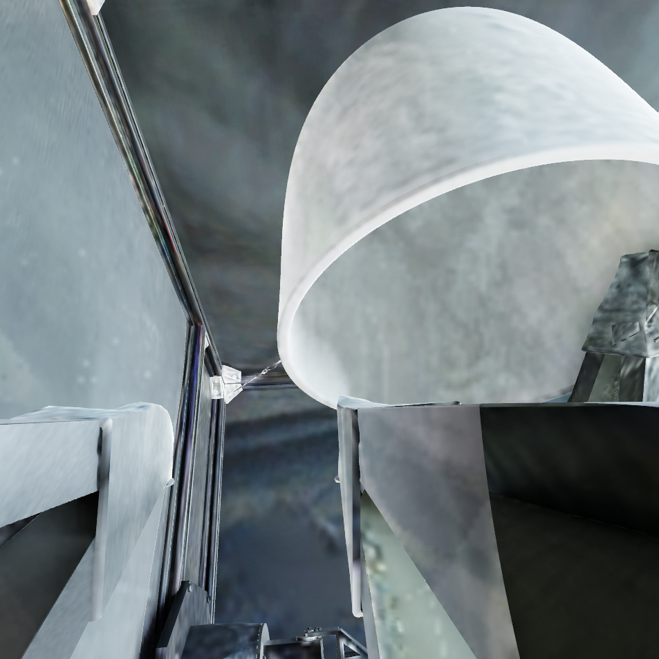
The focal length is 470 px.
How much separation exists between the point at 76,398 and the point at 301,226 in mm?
270

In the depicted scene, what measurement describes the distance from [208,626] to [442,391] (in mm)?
420

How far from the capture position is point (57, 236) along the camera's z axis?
30.8 cm

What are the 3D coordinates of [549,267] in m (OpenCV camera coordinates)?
(0.089, -0.025, 0.191)

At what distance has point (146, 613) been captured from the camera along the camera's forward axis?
1.393 ft

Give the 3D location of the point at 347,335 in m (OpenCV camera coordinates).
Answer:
(0.007, 0.002, 0.189)

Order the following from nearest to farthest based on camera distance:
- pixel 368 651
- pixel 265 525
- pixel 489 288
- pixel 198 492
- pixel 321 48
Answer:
1. pixel 368 651
2. pixel 489 288
3. pixel 321 48
4. pixel 198 492
5. pixel 265 525

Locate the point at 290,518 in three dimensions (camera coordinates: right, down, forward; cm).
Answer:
(-6.1, 29.4, 72.0)

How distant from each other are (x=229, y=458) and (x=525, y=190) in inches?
26.77

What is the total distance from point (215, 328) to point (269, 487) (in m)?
0.268

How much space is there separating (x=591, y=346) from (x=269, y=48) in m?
0.386

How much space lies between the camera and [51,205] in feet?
0.998

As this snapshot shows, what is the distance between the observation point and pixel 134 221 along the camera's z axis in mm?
456

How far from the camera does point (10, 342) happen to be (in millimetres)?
252

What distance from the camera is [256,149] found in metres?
0.478

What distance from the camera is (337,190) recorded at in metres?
0.111

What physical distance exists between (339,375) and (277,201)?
38.9 cm

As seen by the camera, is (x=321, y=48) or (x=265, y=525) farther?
(x=265, y=525)

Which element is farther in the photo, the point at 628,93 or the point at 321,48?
the point at 321,48

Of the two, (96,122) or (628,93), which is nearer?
(628,93)

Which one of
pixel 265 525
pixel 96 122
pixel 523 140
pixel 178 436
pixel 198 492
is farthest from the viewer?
pixel 265 525

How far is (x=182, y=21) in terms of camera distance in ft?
1.245

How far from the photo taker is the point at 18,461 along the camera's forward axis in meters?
0.044
